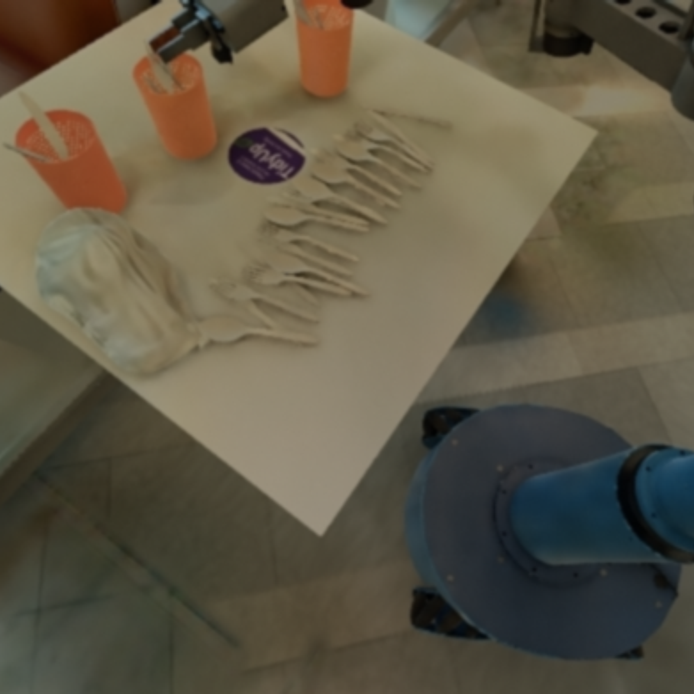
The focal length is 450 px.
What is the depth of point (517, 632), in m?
0.880
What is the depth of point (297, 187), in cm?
64.9
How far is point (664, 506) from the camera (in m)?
0.579
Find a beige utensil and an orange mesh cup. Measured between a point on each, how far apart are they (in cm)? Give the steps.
Beige utensil: at (272, 213), depth ≈ 64.4 cm
Orange mesh cup: at (91, 176), depth ≈ 55.7 cm
Gap in the image plane ≈ 20.9 cm
Depth gap = 64.4 - 55.7 = 8.7 cm
Total distance = √(gap in the image plane² + depth gap²) = √(20.9² + 8.7²) = 22.6 cm
